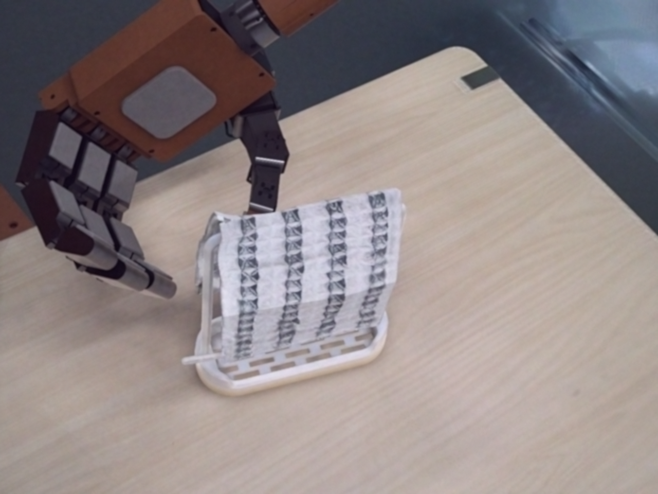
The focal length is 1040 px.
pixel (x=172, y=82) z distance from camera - 81.5 cm
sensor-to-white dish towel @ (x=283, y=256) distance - 74.2 cm
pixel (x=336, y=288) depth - 76.7 cm
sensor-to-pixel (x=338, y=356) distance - 88.5 cm
